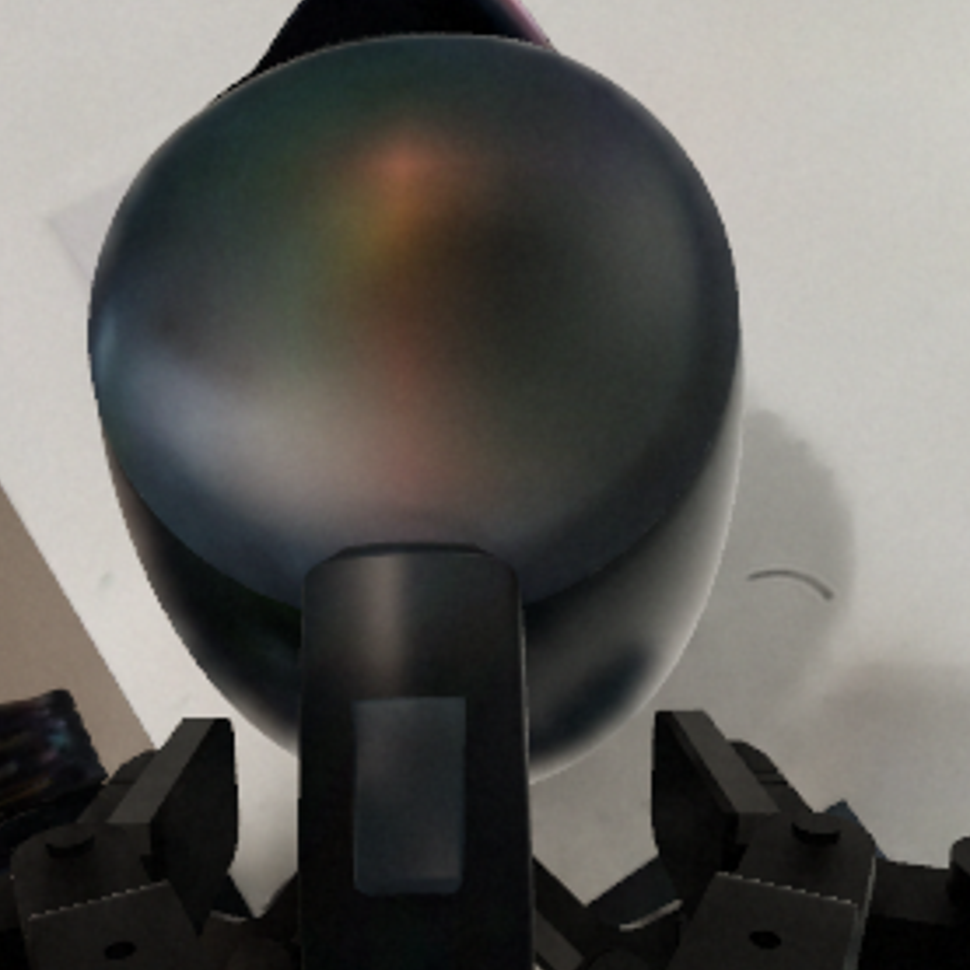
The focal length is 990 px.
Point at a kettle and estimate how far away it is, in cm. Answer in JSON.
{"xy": [330, 309], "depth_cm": 15.9}
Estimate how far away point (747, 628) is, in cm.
42.1
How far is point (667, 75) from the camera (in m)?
0.457
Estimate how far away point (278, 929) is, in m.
0.182
